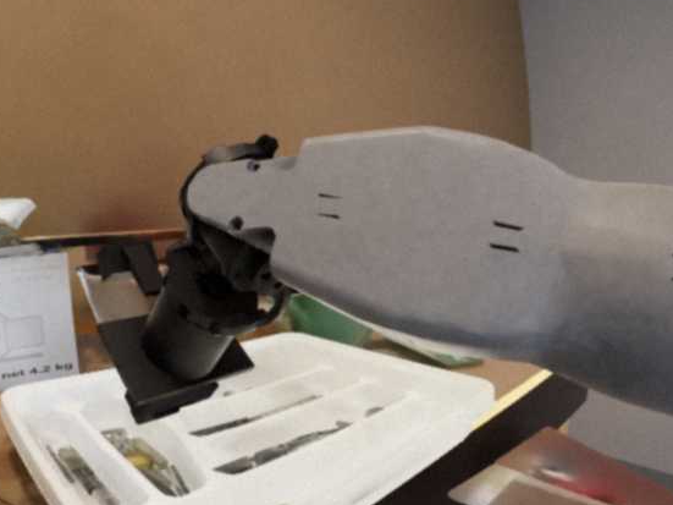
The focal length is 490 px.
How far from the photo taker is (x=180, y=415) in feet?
1.485

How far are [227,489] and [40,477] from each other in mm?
137

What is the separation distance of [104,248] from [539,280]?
0.305 metres

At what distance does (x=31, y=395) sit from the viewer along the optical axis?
0.398 m

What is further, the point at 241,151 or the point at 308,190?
the point at 241,151

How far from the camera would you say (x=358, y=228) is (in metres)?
0.202

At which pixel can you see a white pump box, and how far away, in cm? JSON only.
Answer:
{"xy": [18, 301], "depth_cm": 54.2}

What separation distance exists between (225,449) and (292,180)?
0.295 metres

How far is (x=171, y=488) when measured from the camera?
36.0 centimetres

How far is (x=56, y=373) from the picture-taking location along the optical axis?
0.581m

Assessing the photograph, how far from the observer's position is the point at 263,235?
8.68 inches

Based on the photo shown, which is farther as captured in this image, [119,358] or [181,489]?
[181,489]

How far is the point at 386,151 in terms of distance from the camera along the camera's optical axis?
20.8 cm

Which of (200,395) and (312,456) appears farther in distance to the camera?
(312,456)

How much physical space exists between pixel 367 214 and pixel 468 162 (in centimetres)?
4.8

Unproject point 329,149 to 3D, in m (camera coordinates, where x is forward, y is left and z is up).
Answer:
(0.216, 0.003, 0.046)

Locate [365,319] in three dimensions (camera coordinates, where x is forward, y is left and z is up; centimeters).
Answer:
(19.6, -1.2, -2.7)

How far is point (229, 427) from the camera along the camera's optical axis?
47.5 cm

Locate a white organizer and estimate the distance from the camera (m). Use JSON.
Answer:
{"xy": [329, 367], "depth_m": 0.611}
